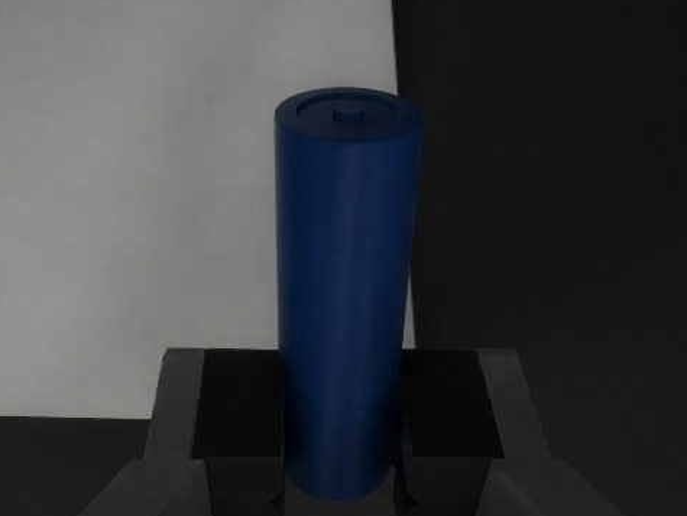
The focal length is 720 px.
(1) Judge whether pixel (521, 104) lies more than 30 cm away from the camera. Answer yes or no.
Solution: no
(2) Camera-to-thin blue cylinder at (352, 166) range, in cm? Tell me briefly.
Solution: Approximately 6.7 cm.
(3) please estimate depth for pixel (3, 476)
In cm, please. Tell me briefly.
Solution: Maybe 26.4 cm.
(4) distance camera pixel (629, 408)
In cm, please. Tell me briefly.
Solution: About 20.2 cm from the camera.
